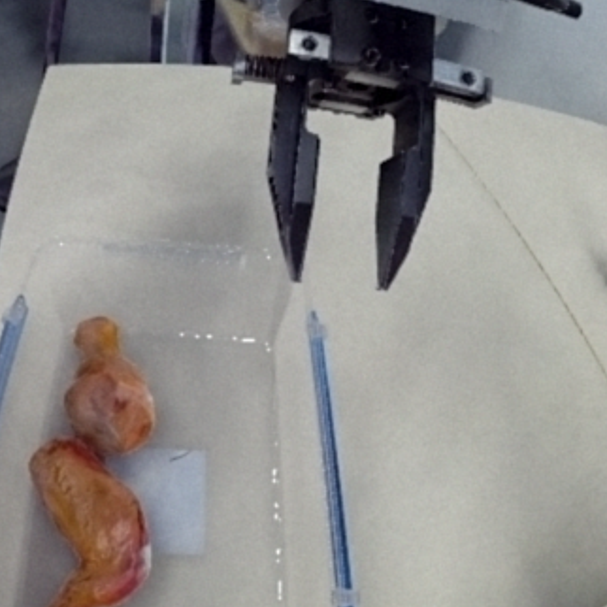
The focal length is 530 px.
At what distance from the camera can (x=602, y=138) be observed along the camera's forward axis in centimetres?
64.5

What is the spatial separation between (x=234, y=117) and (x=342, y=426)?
0.30 meters

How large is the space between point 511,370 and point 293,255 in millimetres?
193

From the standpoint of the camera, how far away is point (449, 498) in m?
0.24

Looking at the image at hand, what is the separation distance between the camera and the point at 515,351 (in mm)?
323

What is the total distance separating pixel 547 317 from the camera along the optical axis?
0.35m

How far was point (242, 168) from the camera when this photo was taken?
15.49 inches

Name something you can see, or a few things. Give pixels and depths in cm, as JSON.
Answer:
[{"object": "curved orange-brown food", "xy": [72, 504], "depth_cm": 18.2}]

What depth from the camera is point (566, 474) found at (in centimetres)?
26.8

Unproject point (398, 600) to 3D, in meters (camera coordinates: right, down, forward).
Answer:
(0.044, 0.129, 0.206)

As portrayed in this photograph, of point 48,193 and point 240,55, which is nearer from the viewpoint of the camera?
point 240,55

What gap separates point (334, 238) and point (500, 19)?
0.24m

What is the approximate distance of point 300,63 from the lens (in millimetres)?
172

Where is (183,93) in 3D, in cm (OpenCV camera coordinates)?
(-10.9, -19.8, 46.3)

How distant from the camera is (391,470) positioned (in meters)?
0.25

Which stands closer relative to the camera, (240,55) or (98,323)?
(240,55)

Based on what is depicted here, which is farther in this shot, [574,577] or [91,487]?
[574,577]

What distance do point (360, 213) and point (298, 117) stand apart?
0.687 feet
